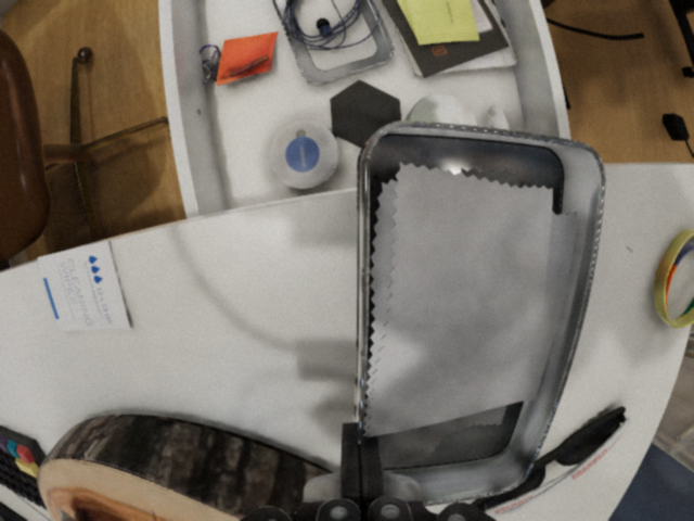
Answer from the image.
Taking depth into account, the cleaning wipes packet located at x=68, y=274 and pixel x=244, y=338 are 127 millimetres apart.
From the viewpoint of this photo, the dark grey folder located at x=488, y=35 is 242 millimetres away.
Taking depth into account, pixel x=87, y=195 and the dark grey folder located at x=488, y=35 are 1050 millimetres apart.
